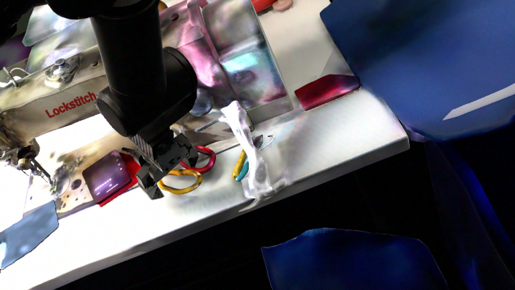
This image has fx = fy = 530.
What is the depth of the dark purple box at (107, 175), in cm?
109.5
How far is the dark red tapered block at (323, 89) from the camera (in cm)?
106.0
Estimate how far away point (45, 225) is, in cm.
112.6
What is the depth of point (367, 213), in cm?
155.6
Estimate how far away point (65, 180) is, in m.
1.205
